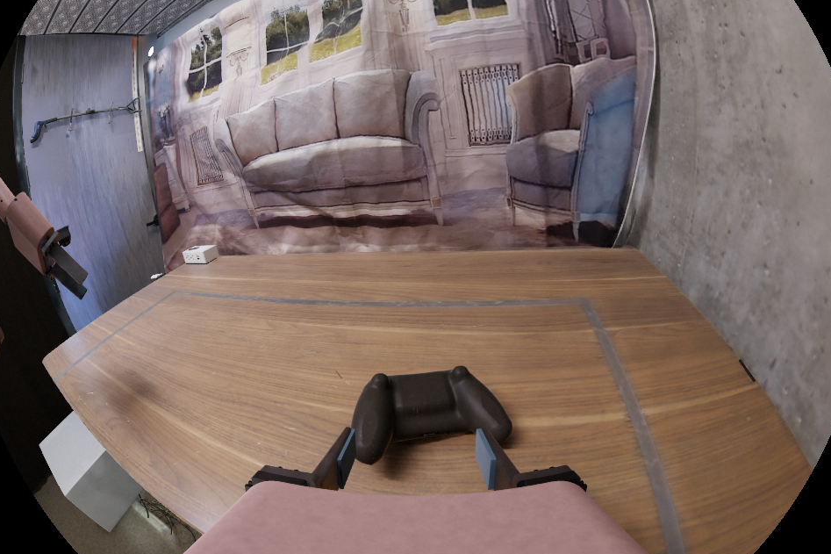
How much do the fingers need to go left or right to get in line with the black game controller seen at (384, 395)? 3.1 centimeters to the left, more or less.
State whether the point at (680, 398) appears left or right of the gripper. Right, no doubt.
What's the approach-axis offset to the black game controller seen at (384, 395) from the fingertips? Approx. 11.7 centimeters.
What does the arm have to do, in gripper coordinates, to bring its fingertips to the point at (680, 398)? It's 32.6 centimeters to the right, 4.4 centimeters down and 8.8 centimeters forward in the gripper's frame.
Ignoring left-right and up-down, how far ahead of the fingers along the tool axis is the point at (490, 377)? The point at (490, 377): 19.9 centimeters.
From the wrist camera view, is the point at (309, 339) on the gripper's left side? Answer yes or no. yes
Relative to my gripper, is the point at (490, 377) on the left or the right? right
